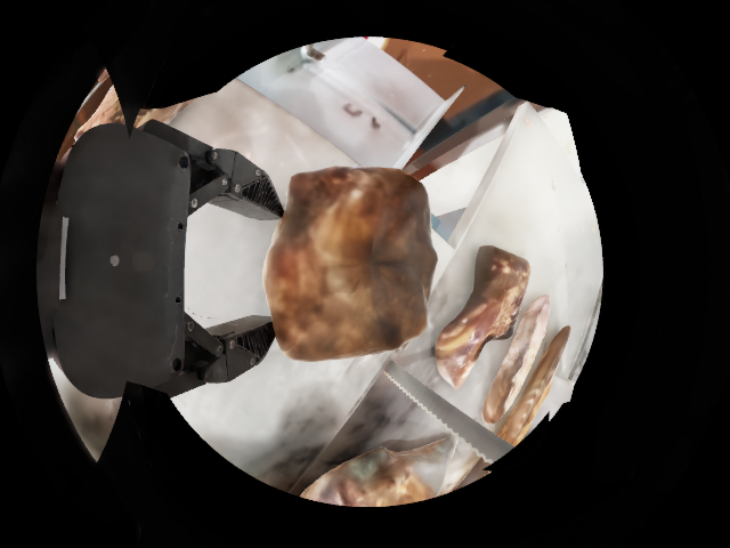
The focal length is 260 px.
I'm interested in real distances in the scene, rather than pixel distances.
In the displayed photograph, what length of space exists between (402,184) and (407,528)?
190mm

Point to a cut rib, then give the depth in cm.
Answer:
(525, 345), 27.7 cm

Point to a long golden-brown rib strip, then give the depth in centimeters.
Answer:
(540,394), 29.8 centimeters

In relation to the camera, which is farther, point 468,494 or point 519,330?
point 519,330

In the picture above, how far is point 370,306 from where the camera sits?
166 mm

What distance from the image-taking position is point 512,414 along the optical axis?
30.4 centimetres

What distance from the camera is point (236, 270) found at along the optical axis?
198mm

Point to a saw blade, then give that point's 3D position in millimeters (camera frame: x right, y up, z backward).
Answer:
(414, 387), at (40, -91, -192)

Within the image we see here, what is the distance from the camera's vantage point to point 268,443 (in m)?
0.205

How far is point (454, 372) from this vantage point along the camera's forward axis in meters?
0.253

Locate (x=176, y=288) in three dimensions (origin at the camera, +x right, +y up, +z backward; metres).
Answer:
(-0.061, -0.005, -0.069)

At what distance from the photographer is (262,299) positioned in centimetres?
20.5

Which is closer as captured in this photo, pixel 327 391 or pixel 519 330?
pixel 327 391

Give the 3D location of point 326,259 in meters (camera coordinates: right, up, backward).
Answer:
(-0.024, 0.009, -0.161)

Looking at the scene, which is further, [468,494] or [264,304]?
[264,304]

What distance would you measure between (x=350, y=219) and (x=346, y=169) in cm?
4.3

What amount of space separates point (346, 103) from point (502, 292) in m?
0.340

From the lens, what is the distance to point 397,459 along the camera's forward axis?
0.225m

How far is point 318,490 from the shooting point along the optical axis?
0.654 ft

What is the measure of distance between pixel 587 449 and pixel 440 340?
0.254m
